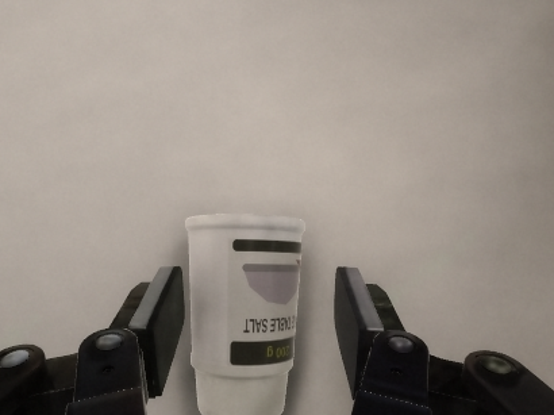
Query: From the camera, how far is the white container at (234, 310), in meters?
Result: about 0.134m
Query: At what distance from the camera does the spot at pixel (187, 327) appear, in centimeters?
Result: about 16.9cm
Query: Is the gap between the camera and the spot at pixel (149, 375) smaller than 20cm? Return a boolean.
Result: true
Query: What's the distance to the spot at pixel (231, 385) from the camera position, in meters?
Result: about 0.134m
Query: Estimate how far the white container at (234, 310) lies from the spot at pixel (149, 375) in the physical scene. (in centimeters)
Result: about 3.6cm
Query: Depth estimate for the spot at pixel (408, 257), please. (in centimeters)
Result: about 18.0cm
